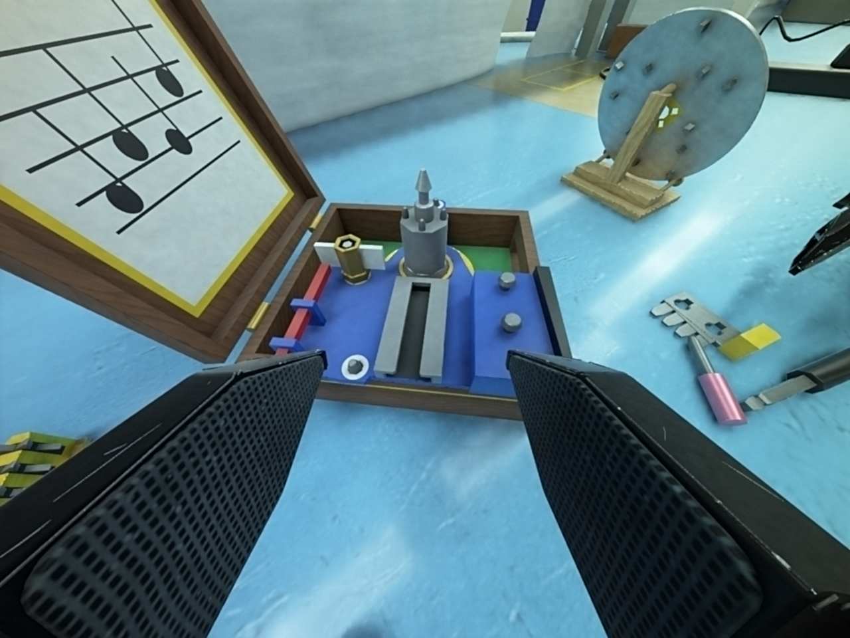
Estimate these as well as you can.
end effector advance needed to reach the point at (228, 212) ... 4 in
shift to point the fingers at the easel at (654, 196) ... 9 in right; 2 in up
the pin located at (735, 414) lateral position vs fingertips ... 7 in right
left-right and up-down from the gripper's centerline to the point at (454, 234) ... 1 in right; 1 in up
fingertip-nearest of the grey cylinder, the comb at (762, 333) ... The grey cylinder
